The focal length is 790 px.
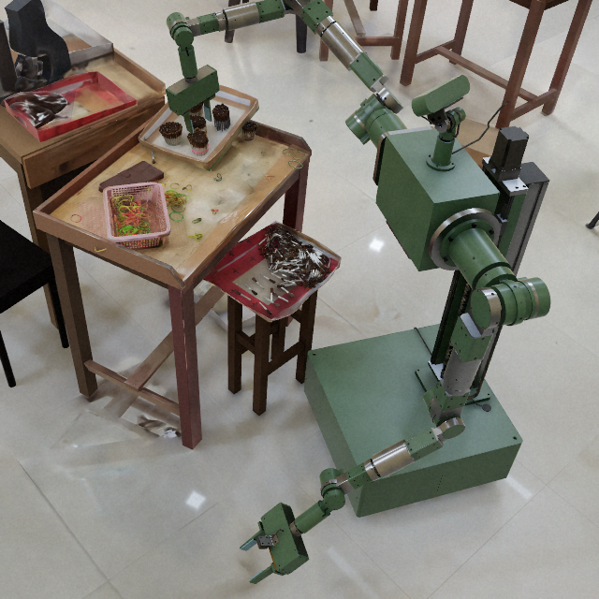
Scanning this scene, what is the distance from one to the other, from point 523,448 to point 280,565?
1077mm

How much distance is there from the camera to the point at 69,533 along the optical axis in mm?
2304

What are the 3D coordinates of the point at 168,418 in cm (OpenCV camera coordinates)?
(-43.5, 39.5, 261.3)

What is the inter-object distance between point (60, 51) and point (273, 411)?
1364 millimetres

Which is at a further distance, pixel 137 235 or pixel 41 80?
pixel 41 80

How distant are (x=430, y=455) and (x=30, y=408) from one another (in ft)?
4.310

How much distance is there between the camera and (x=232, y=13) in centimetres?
212.3

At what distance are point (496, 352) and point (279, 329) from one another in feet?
2.738

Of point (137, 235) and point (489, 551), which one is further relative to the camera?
point (489, 551)

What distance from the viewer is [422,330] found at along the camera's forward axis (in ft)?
8.654

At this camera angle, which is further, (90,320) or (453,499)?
(90,320)

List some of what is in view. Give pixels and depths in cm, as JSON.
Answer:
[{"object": "red tray", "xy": [234, 277], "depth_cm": 236.1}, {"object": "colourful rubber bands", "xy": [126, 227], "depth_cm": 212.5}, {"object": "wooden stool", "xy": [278, 357], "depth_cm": 255.3}, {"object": "pink plastic basket", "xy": [154, 236], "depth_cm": 204.0}]

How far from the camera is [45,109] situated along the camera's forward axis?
8.038 feet

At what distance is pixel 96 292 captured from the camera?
3006 millimetres

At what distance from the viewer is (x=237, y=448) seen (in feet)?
8.354

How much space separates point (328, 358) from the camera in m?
2.523

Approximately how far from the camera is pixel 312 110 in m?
4.016

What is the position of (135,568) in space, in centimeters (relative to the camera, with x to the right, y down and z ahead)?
(-46.6, 76.4, 224.0)
